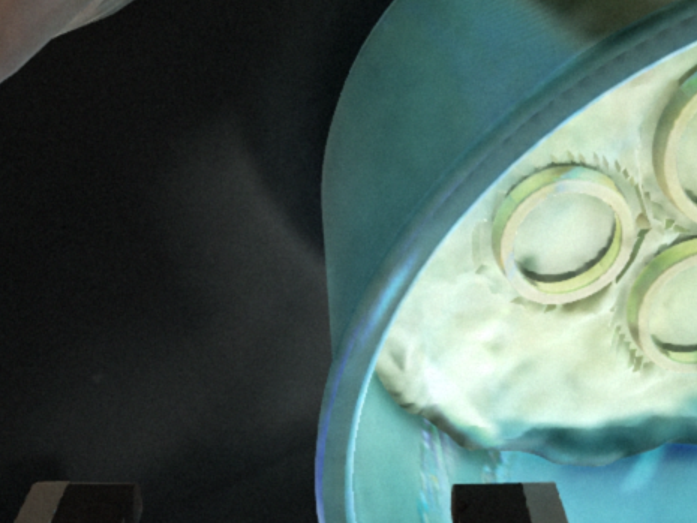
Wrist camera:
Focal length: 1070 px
Operator: How much farther from the viewer is the point at <489, 197> than the point at <502, 120>?
a) 14 cm
b) 9 cm
Robot: b) 9 cm
Operator: What's the distance to the small onion ring @ <511, 222> from the camera position?
a) 76 cm
b) 42 cm
c) 23 cm
Robot: c) 23 cm
Operator: The point at <631, 336> is how far from the camera?
a) 16 cm
b) 26 cm
Robot: b) 26 cm
Operator: Which of the point at <390, 114> or the point at <421, 262> is the shorter distance from the camera?
a) the point at <421, 262>
b) the point at <390, 114>
Robot: a) the point at <421, 262>
Operator: camera to the point at <397, 135> distance pls
a) 19 cm
b) 37 cm
Robot: a) 19 cm
Operator: Tell me the distance from the viewpoint to the point at <640, 257>.
a) 5 cm
b) 53 cm
c) 11 cm
d) 25 cm
Robot: d) 25 cm
